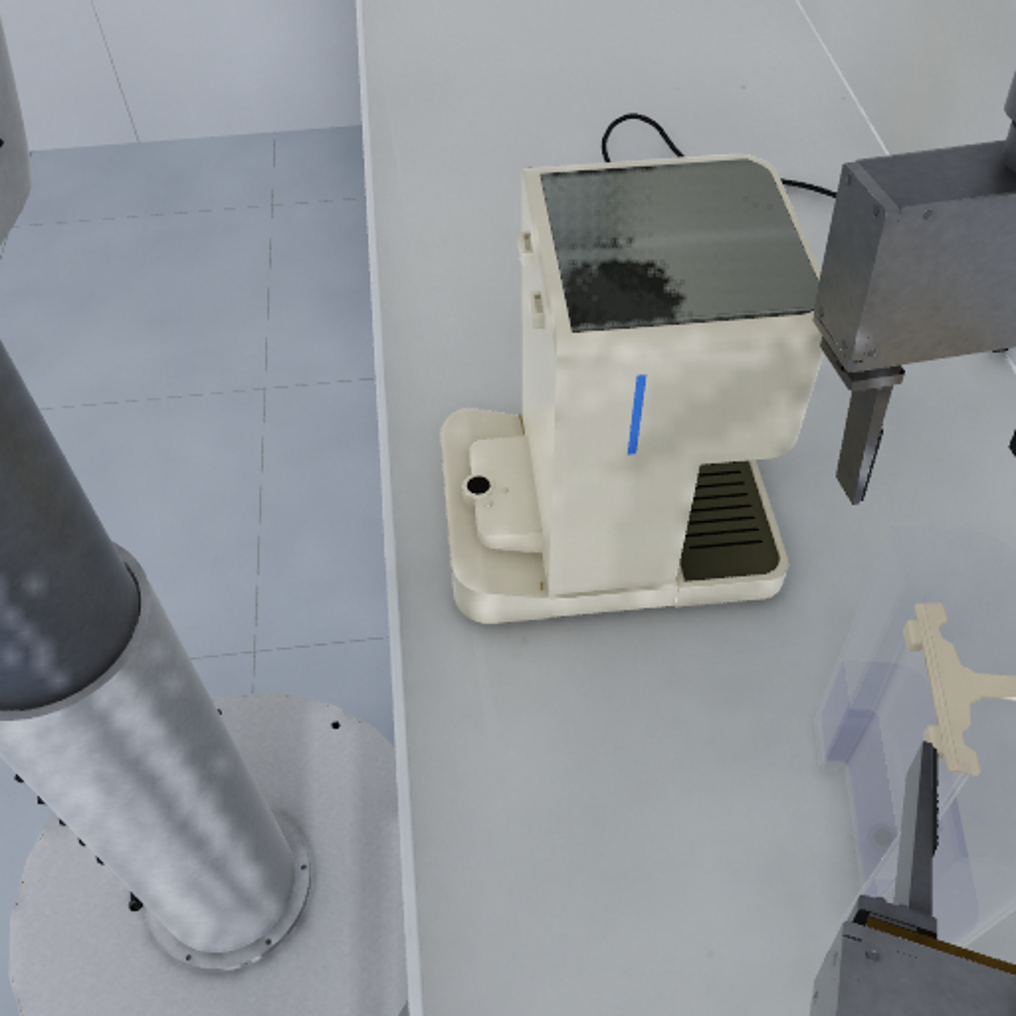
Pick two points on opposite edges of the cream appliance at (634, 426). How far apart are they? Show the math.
True size ≈ 32.8 cm
Edges: (616, 162), (647, 607)
Size in the image = √((647 − 616)² + (607 − 162)²) = 446 px
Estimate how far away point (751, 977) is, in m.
0.643
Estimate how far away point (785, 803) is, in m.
0.711
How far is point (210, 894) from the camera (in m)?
1.026
